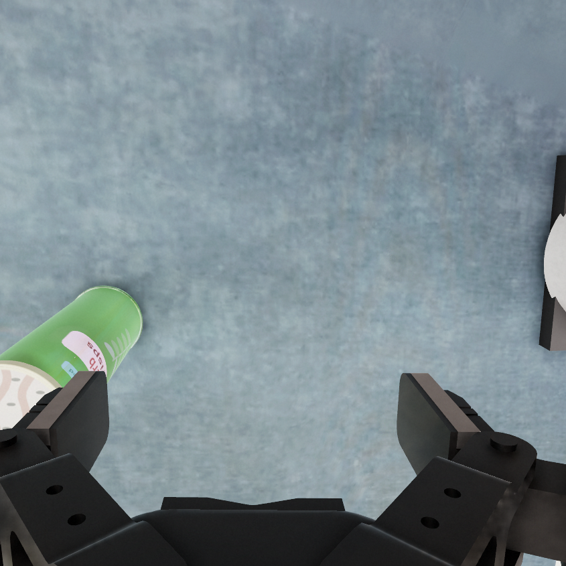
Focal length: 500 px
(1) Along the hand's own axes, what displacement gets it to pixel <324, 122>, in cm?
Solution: right 6.0 centimetres, up 11.0 centimetres and forward 29.7 centimetres
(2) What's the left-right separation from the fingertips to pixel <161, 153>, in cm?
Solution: left 7.8 centimetres
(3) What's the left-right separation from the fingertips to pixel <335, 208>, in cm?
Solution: right 7.2 centimetres
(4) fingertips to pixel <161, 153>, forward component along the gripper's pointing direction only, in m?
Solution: approx. 0.294 metres
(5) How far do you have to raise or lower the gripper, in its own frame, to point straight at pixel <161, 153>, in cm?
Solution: up 8.6 centimetres
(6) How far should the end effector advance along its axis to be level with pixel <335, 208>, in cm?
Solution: approx. 29.7 centimetres
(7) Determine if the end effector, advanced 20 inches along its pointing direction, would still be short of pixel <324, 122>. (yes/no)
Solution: no
